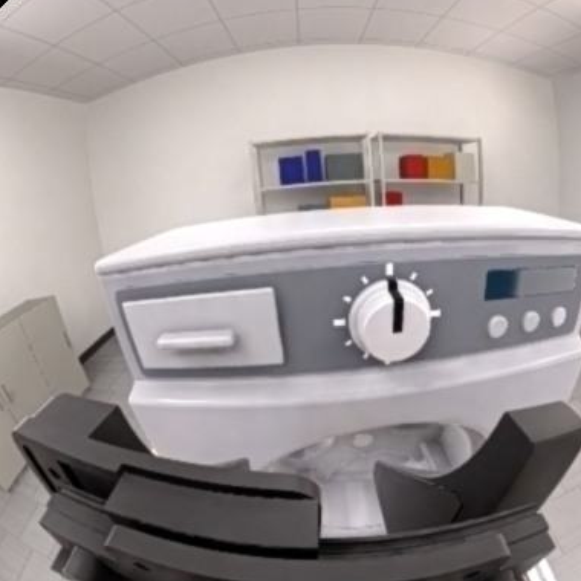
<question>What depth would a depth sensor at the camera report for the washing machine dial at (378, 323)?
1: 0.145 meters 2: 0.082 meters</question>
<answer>1</answer>
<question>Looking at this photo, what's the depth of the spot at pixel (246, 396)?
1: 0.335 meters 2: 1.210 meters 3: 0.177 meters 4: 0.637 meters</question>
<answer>3</answer>
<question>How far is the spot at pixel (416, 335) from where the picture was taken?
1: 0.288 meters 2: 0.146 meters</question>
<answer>2</answer>
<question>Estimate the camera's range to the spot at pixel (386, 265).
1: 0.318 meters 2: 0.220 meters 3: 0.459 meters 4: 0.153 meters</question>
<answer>4</answer>
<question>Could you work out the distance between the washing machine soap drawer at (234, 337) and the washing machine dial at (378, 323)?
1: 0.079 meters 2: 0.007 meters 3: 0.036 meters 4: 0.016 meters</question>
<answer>1</answer>
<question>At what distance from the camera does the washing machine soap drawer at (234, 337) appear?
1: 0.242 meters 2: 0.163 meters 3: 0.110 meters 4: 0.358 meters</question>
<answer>2</answer>
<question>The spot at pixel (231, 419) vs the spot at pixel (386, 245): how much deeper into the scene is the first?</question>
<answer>0.025 meters</answer>
